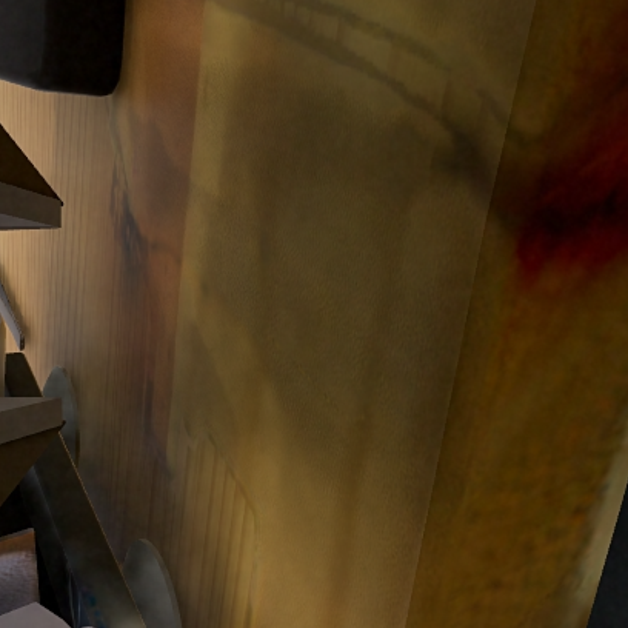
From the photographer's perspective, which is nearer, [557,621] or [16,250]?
[557,621]

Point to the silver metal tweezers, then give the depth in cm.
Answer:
(0,293), 35.8 cm

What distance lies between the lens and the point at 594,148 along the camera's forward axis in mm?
85

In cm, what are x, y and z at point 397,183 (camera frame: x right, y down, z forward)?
(1.1, -1.8, 9.9)

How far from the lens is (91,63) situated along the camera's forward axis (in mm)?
185

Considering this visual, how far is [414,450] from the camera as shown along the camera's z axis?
99 millimetres

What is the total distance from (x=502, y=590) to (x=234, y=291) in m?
0.072

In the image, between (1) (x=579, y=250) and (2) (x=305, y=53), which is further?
(2) (x=305, y=53)

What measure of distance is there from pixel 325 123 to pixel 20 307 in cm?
25.4

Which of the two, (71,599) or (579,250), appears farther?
(71,599)

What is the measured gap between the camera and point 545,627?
117 millimetres

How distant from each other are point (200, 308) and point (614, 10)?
0.103 m

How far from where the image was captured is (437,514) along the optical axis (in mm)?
97

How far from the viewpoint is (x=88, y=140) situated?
22.3 centimetres

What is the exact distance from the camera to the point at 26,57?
18.7 centimetres

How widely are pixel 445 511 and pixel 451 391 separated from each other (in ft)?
0.054

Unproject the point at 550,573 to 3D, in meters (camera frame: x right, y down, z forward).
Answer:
(0.036, 0.040, 0.113)

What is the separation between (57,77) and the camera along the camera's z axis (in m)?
0.183
